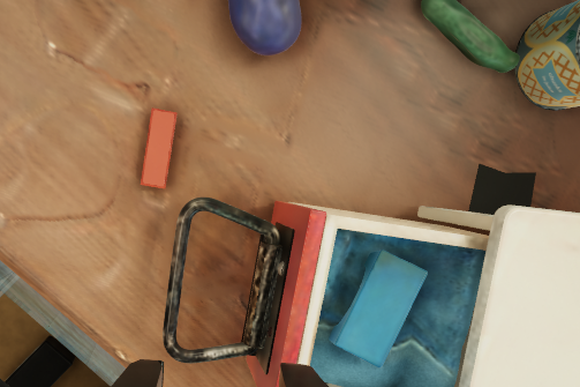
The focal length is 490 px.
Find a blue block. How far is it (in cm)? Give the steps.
Position in the image: (400, 289)
Edge pixels: (354, 354), (401, 258)
Size in the image = sqrt((401 - 354)^2 + (354 - 258)^2) = 107 px
Real size ≈ 5.9 cm
Distance from the camera = focal length * real size / size in the image = 490 * 5.9 / 107 = 27.0 cm
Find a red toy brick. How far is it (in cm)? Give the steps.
Position in the image: (158, 146)
Edge pixels: (152, 187), (164, 109)
Size in the image = sqrt((164 - 152)^2 + (187 - 109)^2) = 79 px
Real size ≈ 4.8 cm
Distance from the camera = focal length * real size / size in the image = 490 * 4.8 / 79 = 29.8 cm
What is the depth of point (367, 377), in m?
0.30
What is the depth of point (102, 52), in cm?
30.3
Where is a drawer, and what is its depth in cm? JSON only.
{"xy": [290, 322], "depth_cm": 25.5}
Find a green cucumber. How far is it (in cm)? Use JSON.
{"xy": [487, 56], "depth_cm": 31.3}
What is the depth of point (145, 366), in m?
0.17
